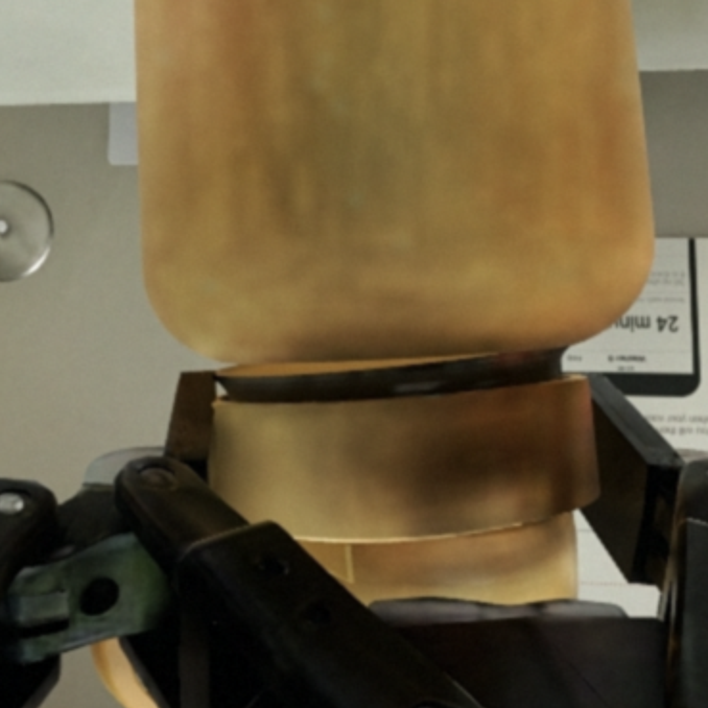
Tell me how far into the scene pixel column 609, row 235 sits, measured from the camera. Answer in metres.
0.124 metres
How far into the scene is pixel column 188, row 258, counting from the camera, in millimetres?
126 millimetres
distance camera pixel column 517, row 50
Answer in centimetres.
11.6 centimetres
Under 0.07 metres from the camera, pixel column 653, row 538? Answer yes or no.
no
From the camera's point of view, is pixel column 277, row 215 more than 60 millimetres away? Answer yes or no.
yes
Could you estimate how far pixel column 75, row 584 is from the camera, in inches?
4.4 inches
